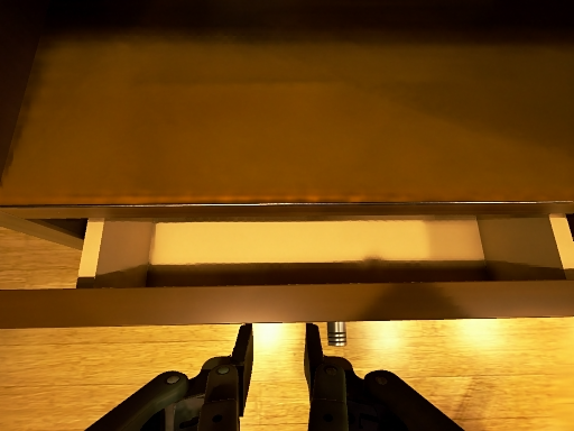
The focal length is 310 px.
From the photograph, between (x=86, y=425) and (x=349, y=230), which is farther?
(x=86, y=425)

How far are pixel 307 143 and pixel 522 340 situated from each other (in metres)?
1.421

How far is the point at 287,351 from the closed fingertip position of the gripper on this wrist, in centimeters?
104.6

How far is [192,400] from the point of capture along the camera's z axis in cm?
11.6

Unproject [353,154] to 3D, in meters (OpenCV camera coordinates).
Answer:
(0.032, -0.029, 0.146)

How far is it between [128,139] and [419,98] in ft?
0.475

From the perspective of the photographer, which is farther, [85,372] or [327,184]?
[85,372]

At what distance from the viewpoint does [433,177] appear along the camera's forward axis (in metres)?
0.143

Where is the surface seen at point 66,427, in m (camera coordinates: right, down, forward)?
(-0.749, 0.719, 1.044)

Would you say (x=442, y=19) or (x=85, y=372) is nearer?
(x=442, y=19)

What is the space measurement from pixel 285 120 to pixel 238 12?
0.073 metres

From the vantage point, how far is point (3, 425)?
1042 mm

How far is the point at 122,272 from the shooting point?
0.692ft

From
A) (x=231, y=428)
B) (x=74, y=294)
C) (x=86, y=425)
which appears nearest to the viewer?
(x=231, y=428)

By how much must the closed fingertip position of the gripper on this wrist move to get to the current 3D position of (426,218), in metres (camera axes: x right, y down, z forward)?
(0.126, -0.067, 0.097)

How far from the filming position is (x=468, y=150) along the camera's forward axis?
0.483ft

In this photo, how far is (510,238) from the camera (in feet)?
0.747

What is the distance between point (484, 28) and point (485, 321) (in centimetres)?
129.2

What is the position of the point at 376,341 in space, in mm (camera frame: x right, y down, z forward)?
(331, 468, 1139)

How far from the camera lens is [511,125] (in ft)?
0.498

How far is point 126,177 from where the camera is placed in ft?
0.459

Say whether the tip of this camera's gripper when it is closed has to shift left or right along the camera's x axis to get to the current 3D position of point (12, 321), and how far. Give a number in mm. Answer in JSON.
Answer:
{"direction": "left", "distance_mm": 114}

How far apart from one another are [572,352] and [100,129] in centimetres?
161.5

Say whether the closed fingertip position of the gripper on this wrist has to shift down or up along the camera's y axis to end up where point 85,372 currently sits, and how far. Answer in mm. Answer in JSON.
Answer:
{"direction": "down", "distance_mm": 488}

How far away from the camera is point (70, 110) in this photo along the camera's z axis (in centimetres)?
15.0

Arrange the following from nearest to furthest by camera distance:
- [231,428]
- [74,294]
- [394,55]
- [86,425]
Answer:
[231,428]
[74,294]
[394,55]
[86,425]

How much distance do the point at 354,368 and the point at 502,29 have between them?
1.155 meters
